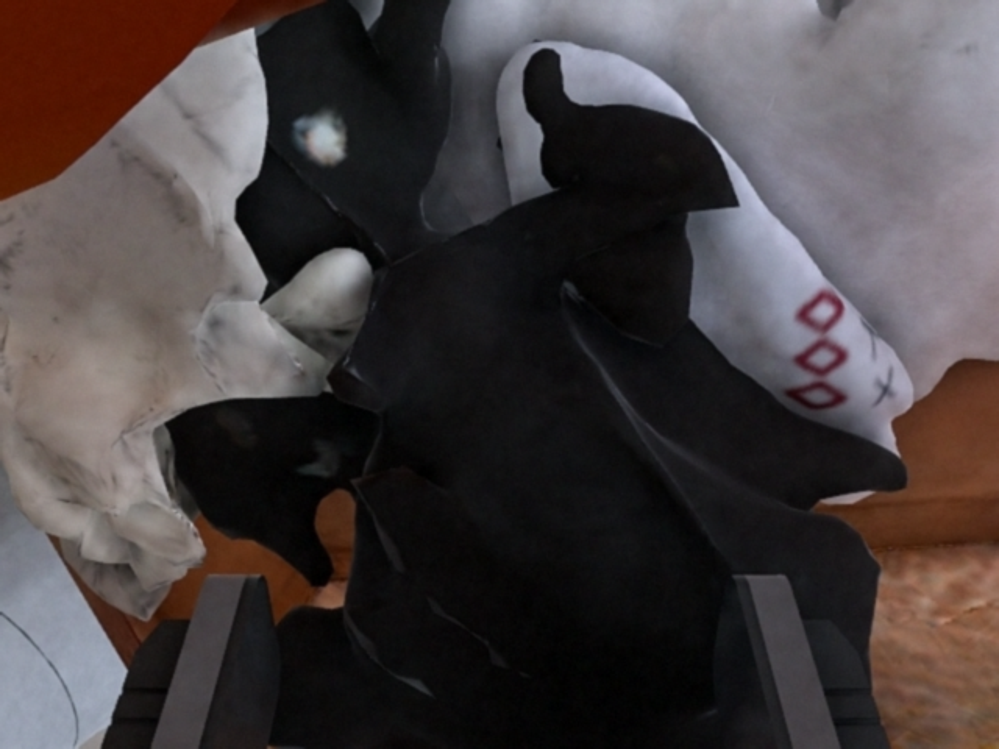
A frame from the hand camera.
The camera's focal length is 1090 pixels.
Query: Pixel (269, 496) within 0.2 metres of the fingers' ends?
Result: yes
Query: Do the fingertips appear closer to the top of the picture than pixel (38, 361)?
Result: no
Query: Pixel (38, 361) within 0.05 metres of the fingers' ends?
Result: no
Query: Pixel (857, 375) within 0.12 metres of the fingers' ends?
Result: yes
